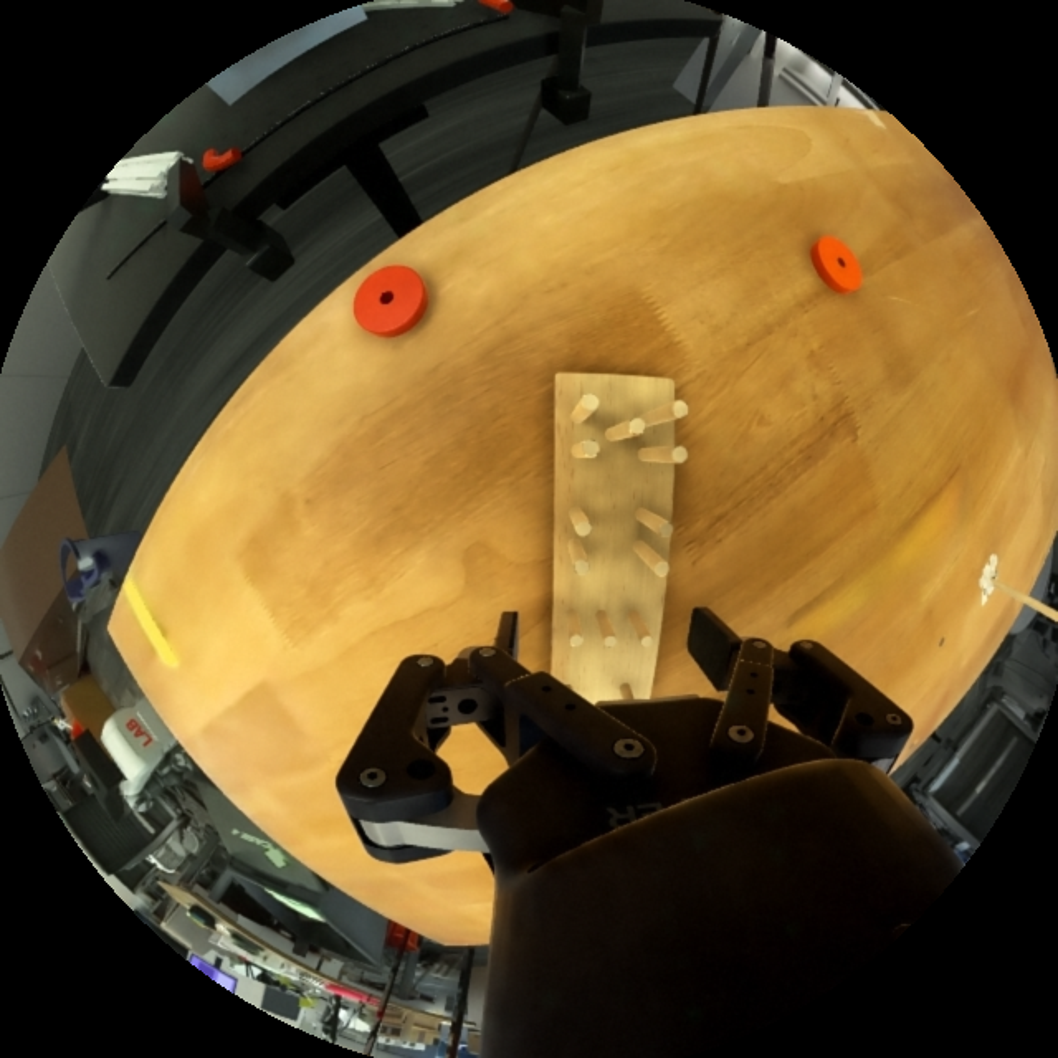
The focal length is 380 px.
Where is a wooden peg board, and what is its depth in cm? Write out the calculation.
Location: (605, 488)
Edges: (553, 537), (670, 539)
Span in the image = √((670 − 553)² + (539 − 537)²) = 117 px
Physical span ≈ 5.2 cm
Distance = focal length × physical span / span in the image = 380 × 5.2 / 117 = 16.9 cm
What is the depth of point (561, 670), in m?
0.174
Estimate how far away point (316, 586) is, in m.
0.183
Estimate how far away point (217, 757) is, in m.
0.226
